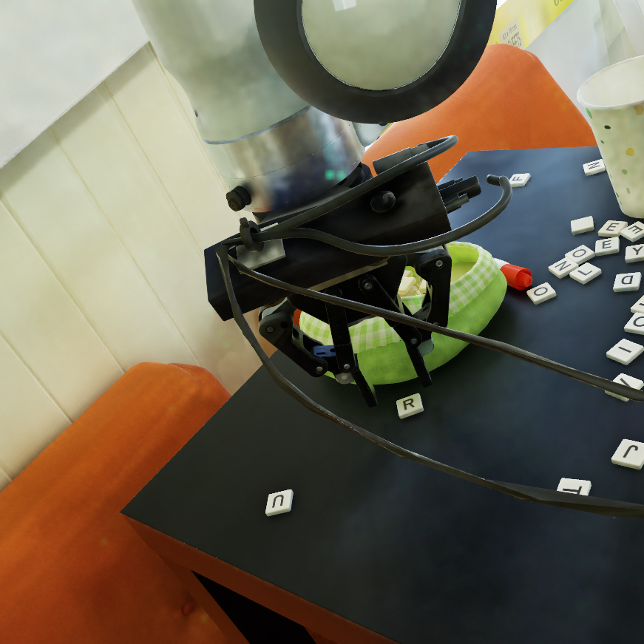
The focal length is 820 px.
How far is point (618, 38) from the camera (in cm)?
190.3
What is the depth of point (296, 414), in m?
0.66
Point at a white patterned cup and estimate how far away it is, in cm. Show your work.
Location: (643, 131)
Endpoints: (632, 217), (636, 57)
Size in the image = √((636 - 632)² + (217 - 57)²) = 160 px
Real size ≈ 13.0 cm
Distance = focal length × real size / size in the image = 820 × 13.0 / 160 = 66.6 cm
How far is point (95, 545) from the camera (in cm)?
78.1
